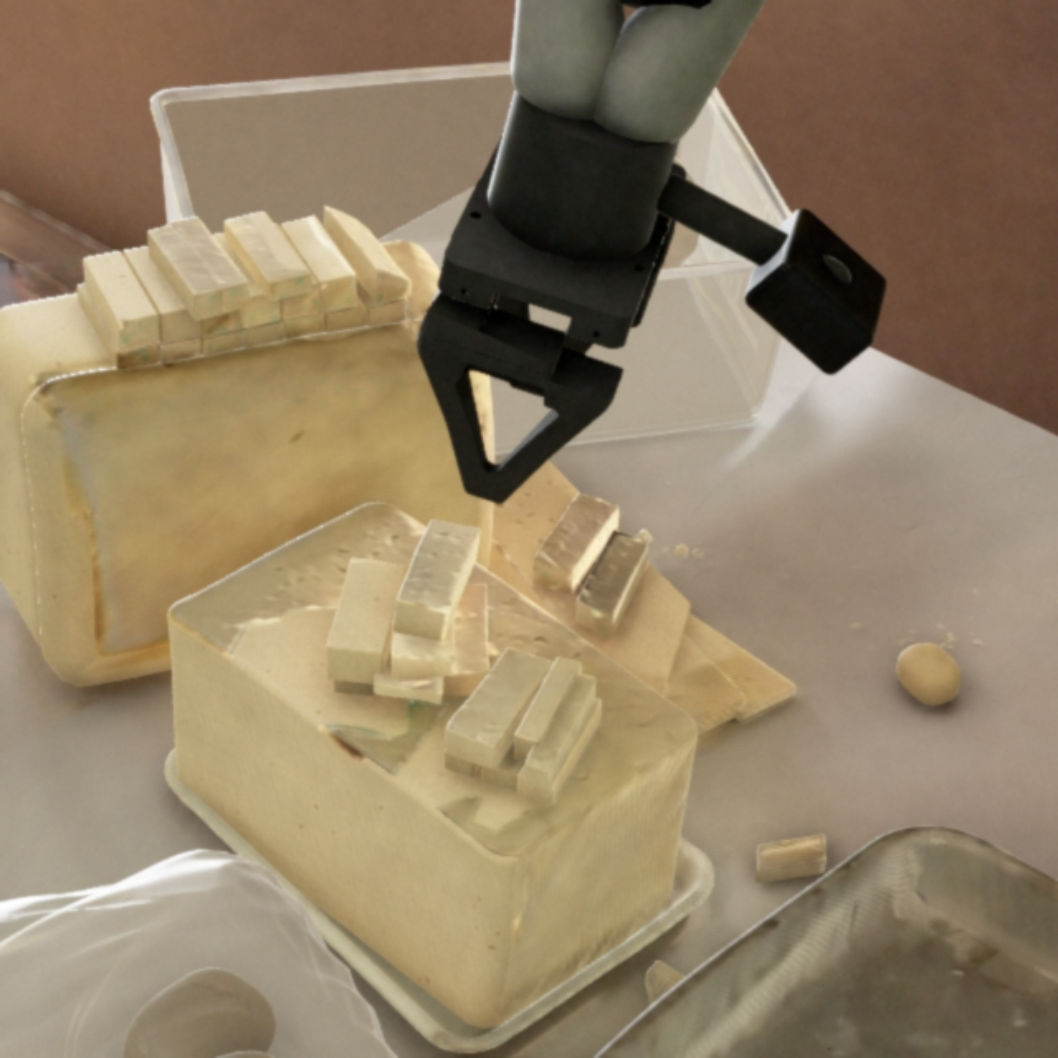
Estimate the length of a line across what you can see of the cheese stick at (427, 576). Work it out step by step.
Physical size ≈ 2.1 cm
Edge pixels: (408, 569), (462, 590)
Size in the image = √((462 − 408)² + (590 − 569)²) = 58 px
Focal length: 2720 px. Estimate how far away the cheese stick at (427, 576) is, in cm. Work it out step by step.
Distance from the camera = focal length × physical size / size in the image = 2720 × 2.1 / 58 = 98.5 cm
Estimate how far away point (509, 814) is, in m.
0.904
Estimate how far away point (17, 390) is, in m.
1.003
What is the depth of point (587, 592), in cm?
108.9
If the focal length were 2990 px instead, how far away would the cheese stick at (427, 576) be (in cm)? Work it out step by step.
Distance from the camera = focal length × physical size / size in the image = 2990 × 2.1 / 58 = 108.3 cm
